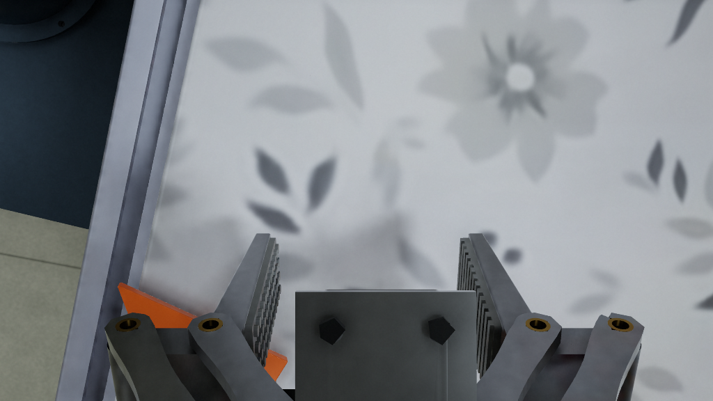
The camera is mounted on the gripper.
Assess if the surface at <221, 302> is at a larger distance from the camera than the surface at <114, 280>. Nope
What's the camera depth reading for the surface at <29, 115> (meters)? 0.68
what depth is the surface at <504, 379> at
(in meters) 0.14
Of the surface at <102, 266> and the surface at <326, 390>, is the latter farther from the camera? Nope
